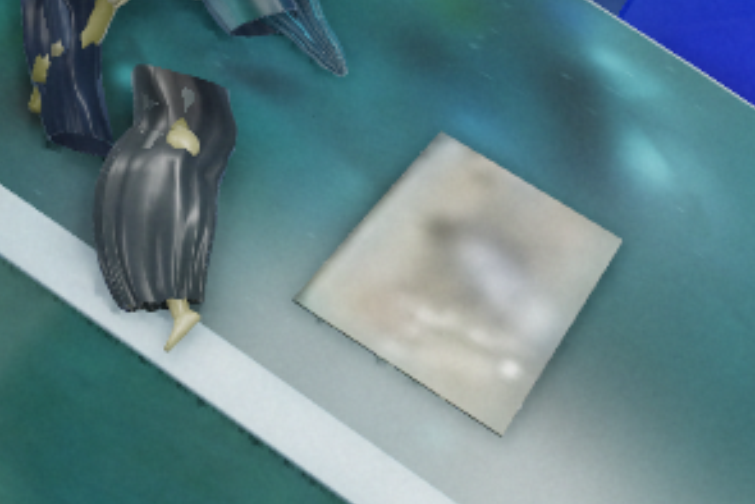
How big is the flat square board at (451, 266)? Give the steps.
Physical size ≈ 16.7 cm
Opposite edges: (368, 212), (562, 339)
Size in the image = √((562 − 368)² + (339 − 212)²) = 232 px
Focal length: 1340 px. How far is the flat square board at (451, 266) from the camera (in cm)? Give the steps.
Depth = focal length × physical size ÷ size in the image = 1340 × 16.7 ÷ 232 = 96.5 cm
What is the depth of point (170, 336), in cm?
90.6
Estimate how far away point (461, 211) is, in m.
0.986
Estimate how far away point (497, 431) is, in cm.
90.7
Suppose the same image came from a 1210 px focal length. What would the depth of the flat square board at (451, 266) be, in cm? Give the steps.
Depth = focal length × physical size ÷ size in the image = 1210 × 16.7 ÷ 232 = 87.1 cm
